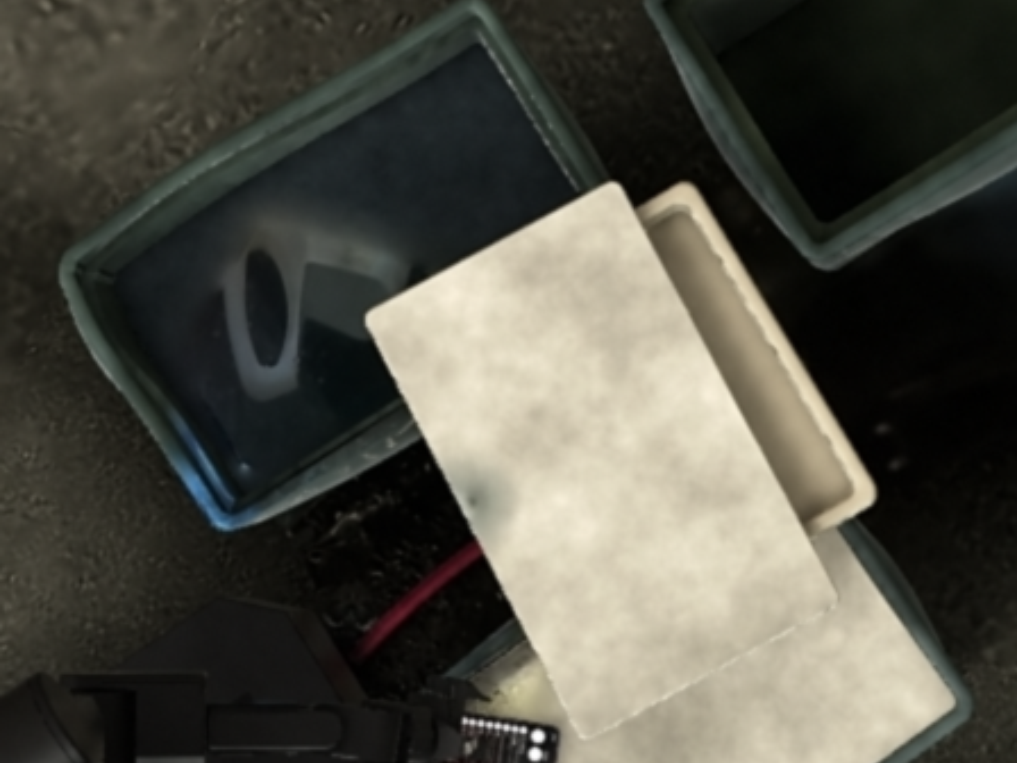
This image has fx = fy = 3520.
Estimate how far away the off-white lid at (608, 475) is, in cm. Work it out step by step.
True span ≈ 55.9 cm
Opposite edges: (487, 247), (713, 672)
Span in pixels = √((713 − 487)² + (672 − 247)²) = 481 px
Depth = focal length × true span / span in pixels = 3520 × 55.9 / 481 = 409.1 cm
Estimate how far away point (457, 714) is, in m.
4.063
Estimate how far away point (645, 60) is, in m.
4.707
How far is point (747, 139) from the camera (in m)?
4.278
